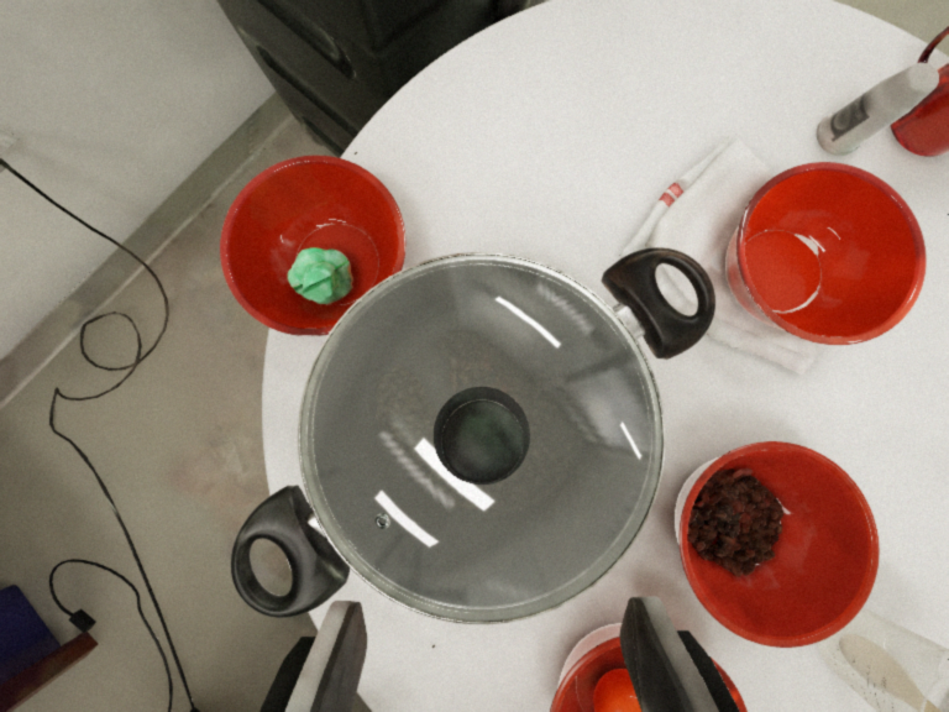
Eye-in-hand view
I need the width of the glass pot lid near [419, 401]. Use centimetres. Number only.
24.5
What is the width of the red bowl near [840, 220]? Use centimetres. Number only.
16.4
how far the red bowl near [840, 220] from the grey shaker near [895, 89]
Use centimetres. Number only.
11.0
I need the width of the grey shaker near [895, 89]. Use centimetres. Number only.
3.9
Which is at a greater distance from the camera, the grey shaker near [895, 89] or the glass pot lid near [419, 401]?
grey shaker
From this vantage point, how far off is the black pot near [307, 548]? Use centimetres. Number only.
23.4
